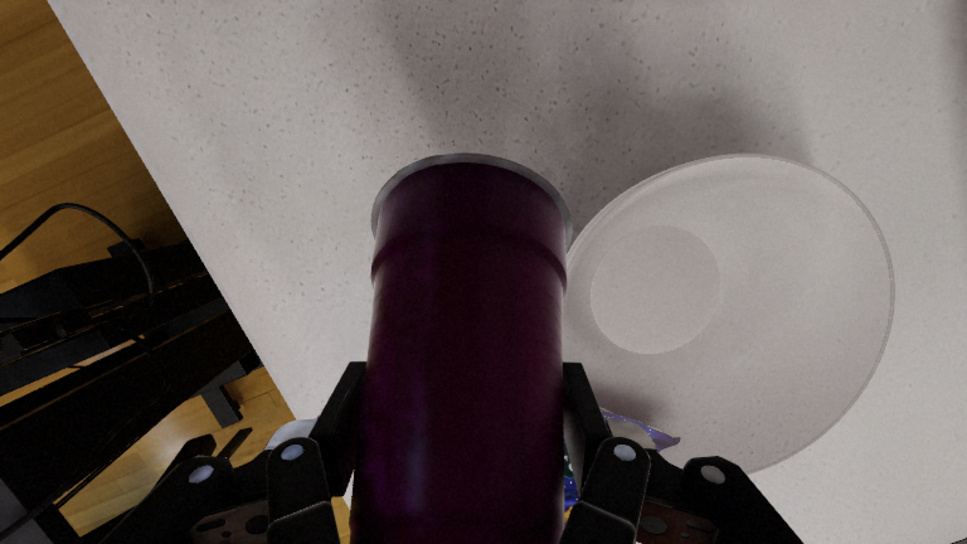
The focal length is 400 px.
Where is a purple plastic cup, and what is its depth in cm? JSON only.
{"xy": [458, 436], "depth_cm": 9.8}
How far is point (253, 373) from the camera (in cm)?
125.1
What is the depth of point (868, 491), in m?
0.367
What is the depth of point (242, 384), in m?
1.258
